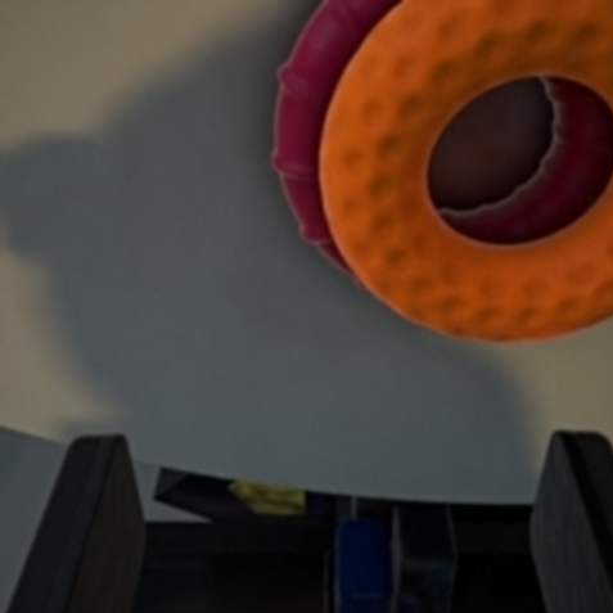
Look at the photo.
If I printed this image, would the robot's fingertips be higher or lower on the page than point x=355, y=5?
lower
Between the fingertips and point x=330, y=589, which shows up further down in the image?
point x=330, y=589
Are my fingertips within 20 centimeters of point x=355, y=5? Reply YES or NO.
YES
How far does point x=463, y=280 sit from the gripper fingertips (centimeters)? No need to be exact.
8
